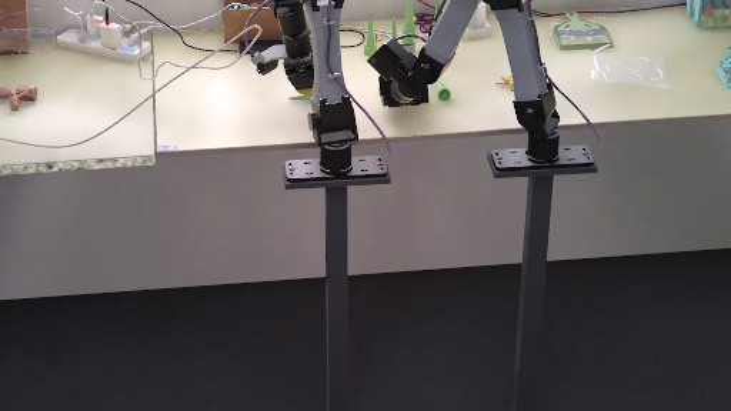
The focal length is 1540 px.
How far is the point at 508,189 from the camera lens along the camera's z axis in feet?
13.140

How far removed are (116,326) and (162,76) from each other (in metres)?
0.761

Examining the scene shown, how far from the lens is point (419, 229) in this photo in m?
4.035

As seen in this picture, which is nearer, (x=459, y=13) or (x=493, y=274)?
(x=459, y=13)

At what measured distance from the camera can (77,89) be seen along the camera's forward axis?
338.7 centimetres

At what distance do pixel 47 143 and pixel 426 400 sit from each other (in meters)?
1.096

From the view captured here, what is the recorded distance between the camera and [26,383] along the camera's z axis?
3.694 metres

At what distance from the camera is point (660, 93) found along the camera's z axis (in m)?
3.391

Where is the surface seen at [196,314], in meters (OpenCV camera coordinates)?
(-0.431, 0.278, 3.931)

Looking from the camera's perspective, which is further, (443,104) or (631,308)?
(631,308)

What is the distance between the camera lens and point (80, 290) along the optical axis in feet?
13.109

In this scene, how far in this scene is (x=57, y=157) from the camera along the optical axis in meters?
3.139

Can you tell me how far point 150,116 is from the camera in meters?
3.287

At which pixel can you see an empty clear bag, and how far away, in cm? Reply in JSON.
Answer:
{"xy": [608, 69], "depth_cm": 347.2}

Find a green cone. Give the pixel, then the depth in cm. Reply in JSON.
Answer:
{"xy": [369, 46], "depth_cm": 352.2}

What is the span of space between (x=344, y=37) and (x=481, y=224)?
71.9 cm

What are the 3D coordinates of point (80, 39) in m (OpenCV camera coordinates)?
(-0.651, -0.380, 3.531)

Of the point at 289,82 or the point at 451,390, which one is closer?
the point at 289,82

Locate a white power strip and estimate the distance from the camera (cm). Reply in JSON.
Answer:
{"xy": [96, 43], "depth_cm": 352.8}

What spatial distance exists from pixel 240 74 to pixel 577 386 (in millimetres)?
1099
